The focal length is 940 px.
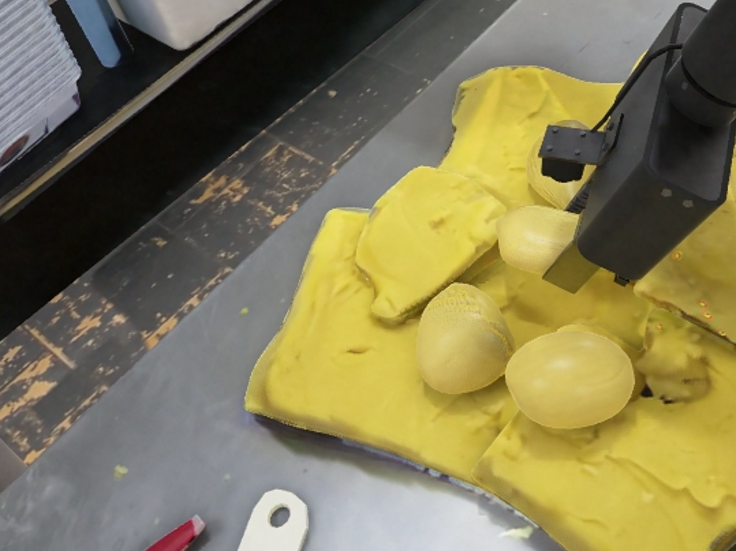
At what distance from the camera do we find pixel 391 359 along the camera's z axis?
2.054ft

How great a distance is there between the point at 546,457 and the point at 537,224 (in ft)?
0.49

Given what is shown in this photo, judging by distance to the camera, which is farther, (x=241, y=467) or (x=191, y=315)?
(x=191, y=315)

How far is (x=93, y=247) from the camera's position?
1.81 m

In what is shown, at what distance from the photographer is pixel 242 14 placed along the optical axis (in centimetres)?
182.4

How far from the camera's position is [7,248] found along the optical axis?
1665mm

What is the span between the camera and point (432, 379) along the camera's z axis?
0.59 meters

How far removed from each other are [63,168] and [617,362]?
135.9 centimetres

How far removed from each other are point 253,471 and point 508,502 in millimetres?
173

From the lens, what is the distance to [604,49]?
810mm

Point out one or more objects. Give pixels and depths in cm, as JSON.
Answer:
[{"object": "blue roll", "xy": [94, 18], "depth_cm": 170.9}, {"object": "yellow dough ball", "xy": [604, 375], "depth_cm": 51.4}]

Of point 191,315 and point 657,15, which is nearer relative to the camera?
point 191,315

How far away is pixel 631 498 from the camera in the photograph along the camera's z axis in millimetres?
518

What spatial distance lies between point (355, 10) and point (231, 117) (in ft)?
1.22

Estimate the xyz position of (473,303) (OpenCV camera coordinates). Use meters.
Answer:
(0.065, 0.018, 0.584)

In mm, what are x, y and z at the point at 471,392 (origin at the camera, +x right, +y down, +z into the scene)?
(68, 76, 609)

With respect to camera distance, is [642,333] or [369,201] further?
[369,201]

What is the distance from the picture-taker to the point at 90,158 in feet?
5.60
